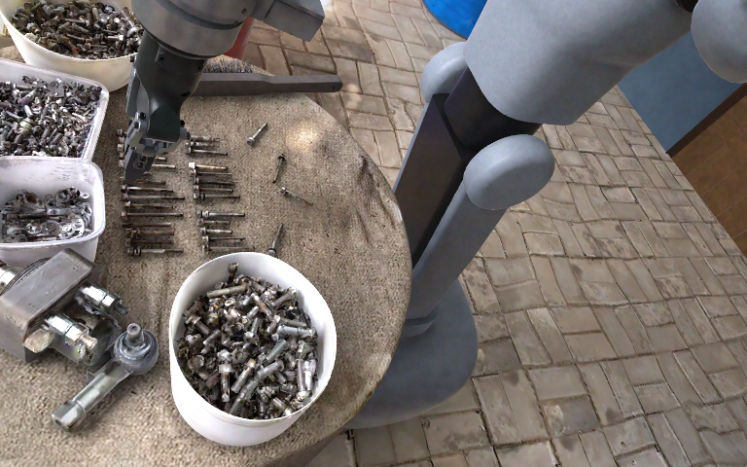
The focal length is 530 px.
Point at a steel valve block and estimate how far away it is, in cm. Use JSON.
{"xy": [31, 325], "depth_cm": 42.2}
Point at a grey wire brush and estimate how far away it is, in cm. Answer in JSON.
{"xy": [221, 82], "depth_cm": 70.7}
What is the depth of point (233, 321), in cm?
47.3
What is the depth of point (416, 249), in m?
1.060
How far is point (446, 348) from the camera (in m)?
1.387
